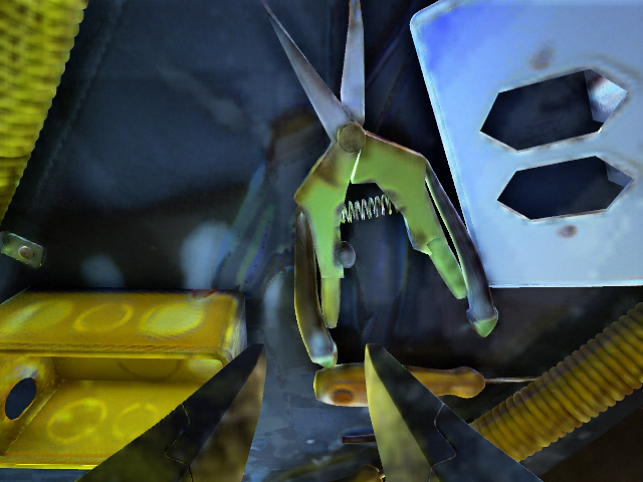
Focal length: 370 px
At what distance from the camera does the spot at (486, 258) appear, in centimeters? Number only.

15.3

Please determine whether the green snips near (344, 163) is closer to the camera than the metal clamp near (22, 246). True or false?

true

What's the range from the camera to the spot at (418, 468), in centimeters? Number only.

6.9

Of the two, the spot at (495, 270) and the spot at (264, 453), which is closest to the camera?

spot at (495, 270)

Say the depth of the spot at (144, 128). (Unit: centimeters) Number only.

14.2

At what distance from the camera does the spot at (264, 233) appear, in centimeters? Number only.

16.2

